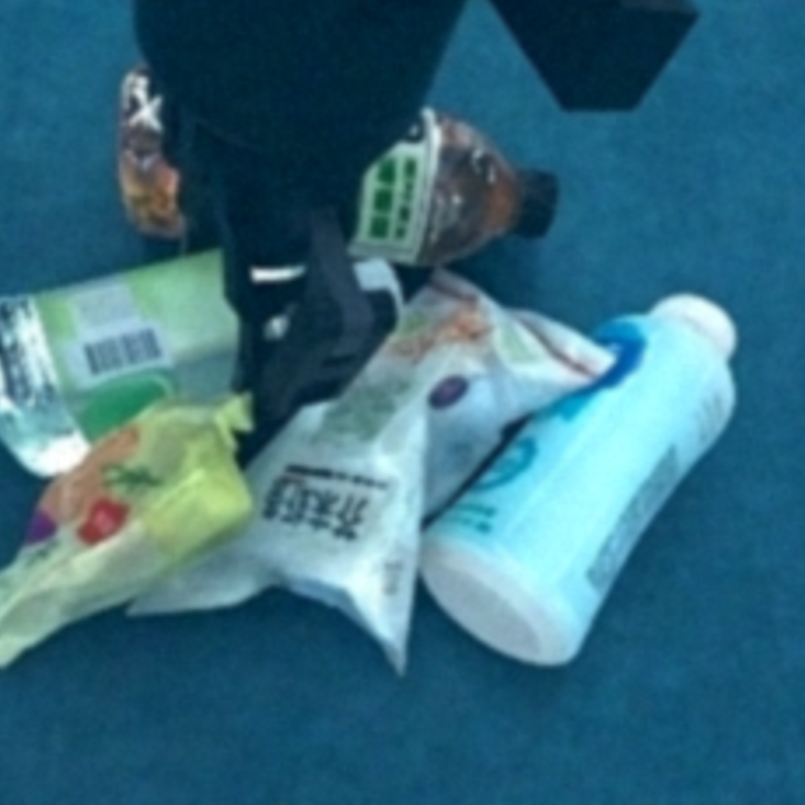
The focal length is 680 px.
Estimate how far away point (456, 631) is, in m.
0.28
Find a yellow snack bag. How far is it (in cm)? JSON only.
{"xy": [145, 509], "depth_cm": 19.0}
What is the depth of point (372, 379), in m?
0.26
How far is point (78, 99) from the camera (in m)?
0.35
